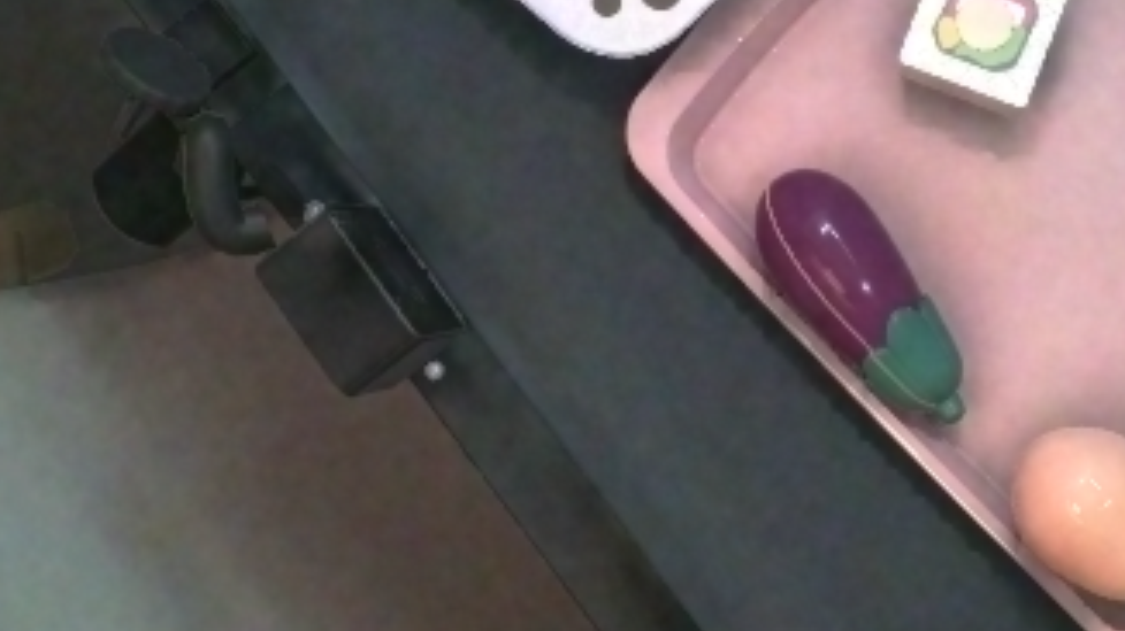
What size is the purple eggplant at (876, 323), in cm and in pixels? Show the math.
Actual size ~ 8.1 cm
Endpoints: (778, 176), (943, 423)
Size in the image = sqrt((943 - 778)**2 + (423 - 176)**2) = 297 px
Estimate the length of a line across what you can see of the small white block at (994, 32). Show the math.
Actual size ~ 3.7 cm
Endpoints: (917, 4), (1045, 52)
Size in the image = sqrt((1045 - 917)**2 + (52 - 4)**2) = 137 px
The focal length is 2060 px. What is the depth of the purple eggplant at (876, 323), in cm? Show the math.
Depth = focal length * actual size / size in the image = 2060 * 8.1 / 297 = 56.2 cm
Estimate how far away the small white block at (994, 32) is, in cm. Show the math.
Depth = focal length * actual size / size in the image = 2060 * 3.7 / 137 = 55.6 cm
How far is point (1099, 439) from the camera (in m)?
0.538
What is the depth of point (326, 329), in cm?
53.5
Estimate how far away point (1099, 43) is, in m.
0.585
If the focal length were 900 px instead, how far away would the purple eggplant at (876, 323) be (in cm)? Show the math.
Depth = focal length * actual size / size in the image = 900 * 8.1 / 297 = 24.5 cm
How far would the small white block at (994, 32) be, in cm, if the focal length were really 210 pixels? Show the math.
Depth = focal length * actual size / size in the image = 210 * 3.7 / 137 = 5.7 cm
